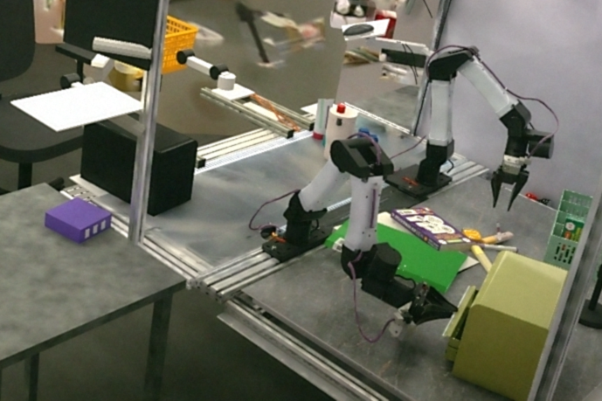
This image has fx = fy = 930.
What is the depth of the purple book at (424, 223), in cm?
259.6
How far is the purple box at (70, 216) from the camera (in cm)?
231.7
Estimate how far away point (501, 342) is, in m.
1.90
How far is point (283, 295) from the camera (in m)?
2.19
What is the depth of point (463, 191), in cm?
281.2
